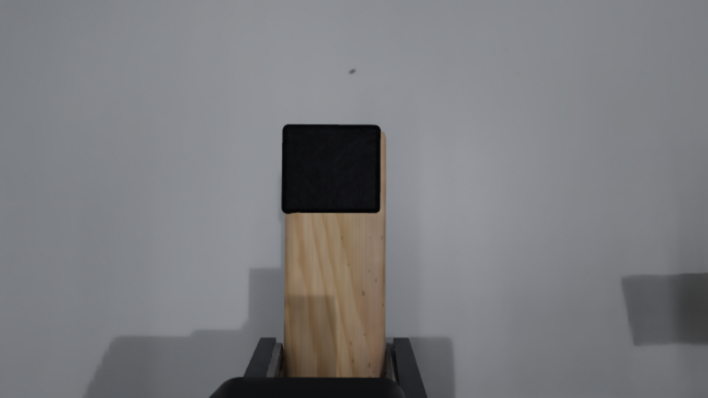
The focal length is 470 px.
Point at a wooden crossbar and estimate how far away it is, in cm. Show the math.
Position in the image: (334, 218)
Edge pixels: (285, 251), (385, 251)
Apparent size = 385 - 285 = 100 px
Real size ~ 2.8 cm
Distance = focal length * real size / apparent size = 470 * 2.8 / 100 = 13.2 cm
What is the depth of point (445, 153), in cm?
23.9
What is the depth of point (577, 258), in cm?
23.7
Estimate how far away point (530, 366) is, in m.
0.235
